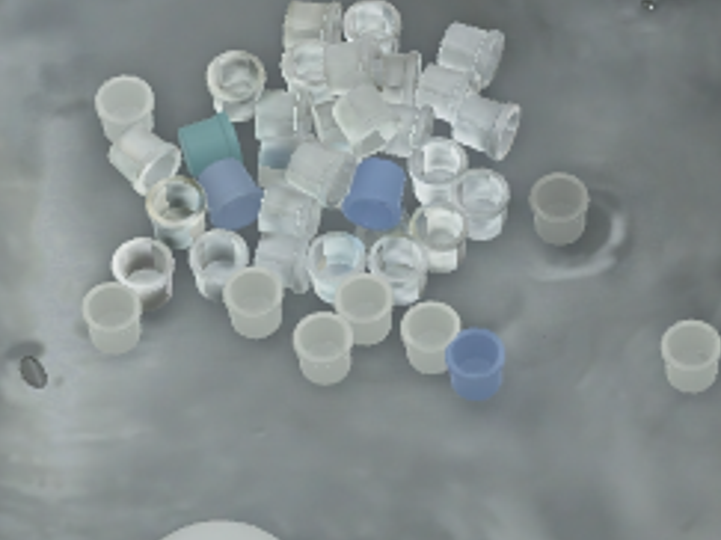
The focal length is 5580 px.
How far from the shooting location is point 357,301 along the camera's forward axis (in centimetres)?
185.1

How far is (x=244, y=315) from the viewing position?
6.023ft

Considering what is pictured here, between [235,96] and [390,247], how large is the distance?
0.079m

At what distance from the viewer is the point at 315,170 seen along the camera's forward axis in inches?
72.63

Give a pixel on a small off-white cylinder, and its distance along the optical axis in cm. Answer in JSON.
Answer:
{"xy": [321, 339], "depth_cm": 184.4}

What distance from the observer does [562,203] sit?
187.0 centimetres

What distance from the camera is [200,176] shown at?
1870 millimetres

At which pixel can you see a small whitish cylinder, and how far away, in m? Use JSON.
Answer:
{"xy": [135, 265], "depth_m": 1.862}

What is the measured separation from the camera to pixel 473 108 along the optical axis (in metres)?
1.873

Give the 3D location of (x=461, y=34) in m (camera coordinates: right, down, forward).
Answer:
(0.034, -0.080, 1.891)

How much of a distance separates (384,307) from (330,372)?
2.8 cm

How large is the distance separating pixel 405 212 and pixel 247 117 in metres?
0.072

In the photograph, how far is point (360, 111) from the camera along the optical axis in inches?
73.07

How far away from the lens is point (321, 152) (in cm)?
184.7

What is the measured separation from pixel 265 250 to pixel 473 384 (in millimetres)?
85

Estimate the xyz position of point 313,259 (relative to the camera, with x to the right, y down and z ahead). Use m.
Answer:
(-0.016, -0.003, 1.846)
